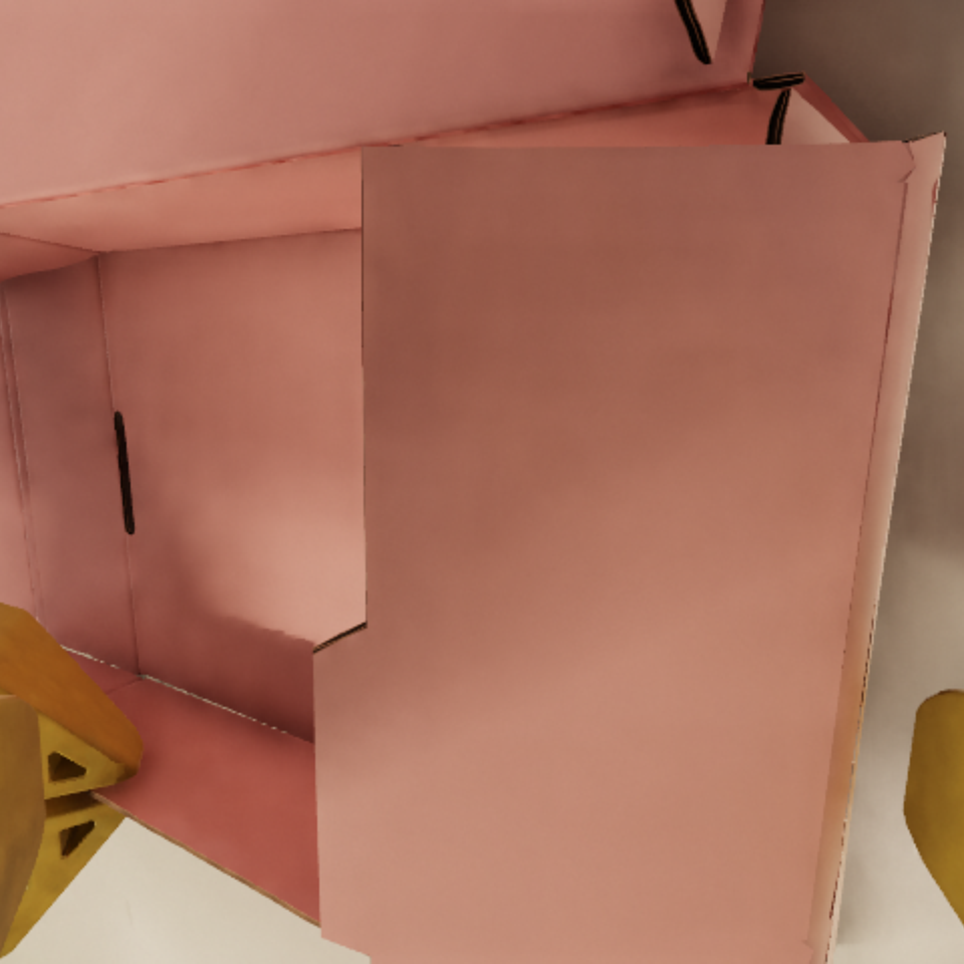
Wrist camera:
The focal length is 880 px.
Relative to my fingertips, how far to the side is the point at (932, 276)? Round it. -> 5 centimetres to the right, more or less.
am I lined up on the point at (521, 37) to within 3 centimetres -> Nope.
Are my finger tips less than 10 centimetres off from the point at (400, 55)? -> Yep.
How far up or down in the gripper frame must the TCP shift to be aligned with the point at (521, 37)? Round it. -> Go 7 centimetres up.
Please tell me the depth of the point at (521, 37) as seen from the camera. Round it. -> Roughly 8 centimetres.
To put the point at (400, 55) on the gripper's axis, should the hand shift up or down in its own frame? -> Go up.
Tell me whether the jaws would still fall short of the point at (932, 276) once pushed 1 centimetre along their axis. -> Yep.
